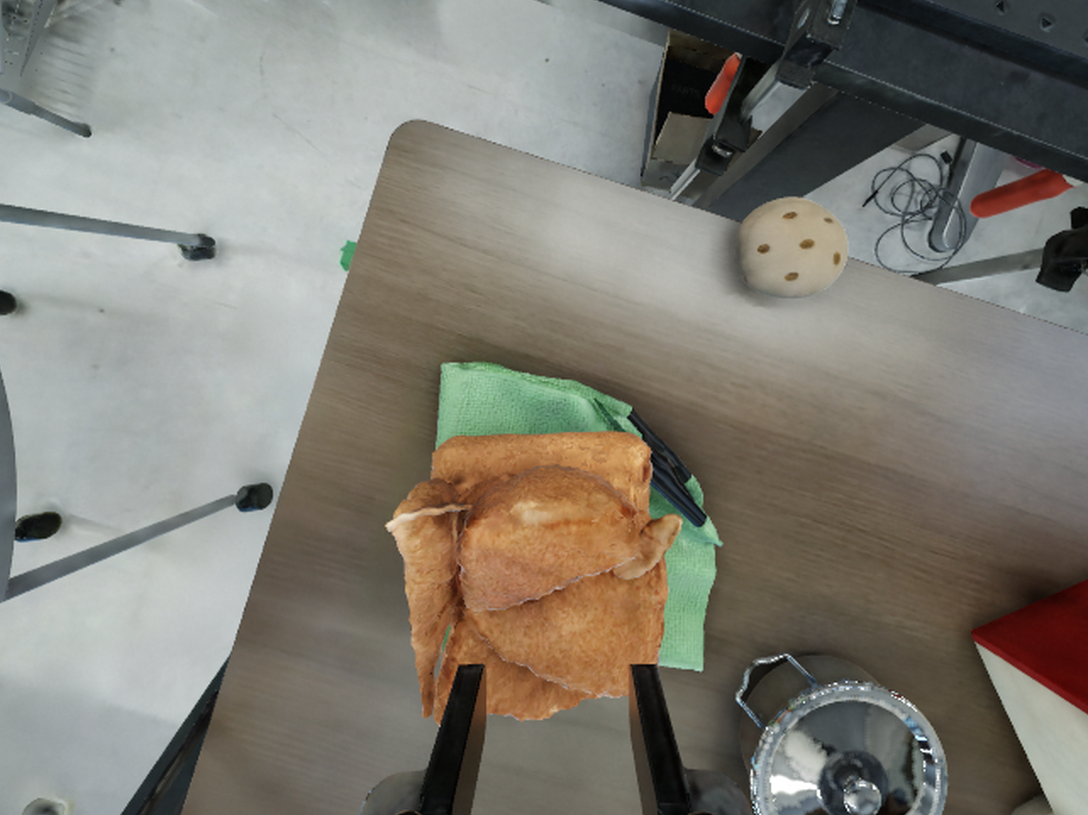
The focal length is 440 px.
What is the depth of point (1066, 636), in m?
0.225
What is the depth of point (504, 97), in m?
0.941
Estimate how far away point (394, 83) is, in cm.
93.4
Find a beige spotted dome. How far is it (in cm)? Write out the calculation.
Position in the image: (805, 263)
Edges: (792, 196), (792, 297)
Apparent size = 297 - 196 = 101 px
True size ≈ 5.2 cm
Distance from the camera = focal length · true size / apparent size = 440 · 5.2 / 101 = 22.7 cm
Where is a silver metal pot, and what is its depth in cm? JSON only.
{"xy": [792, 678], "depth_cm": 23.4}
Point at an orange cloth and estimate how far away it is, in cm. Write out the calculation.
Position in the image: (590, 592)
Edges: (406, 583), (665, 567)
Apparent size = √((665 - 406)² + (583 - 567)²) = 259 px
True size ≈ 10.0 cm
Distance from the camera = focal length · true size / apparent size = 440 · 10.0 / 259 = 17.0 cm
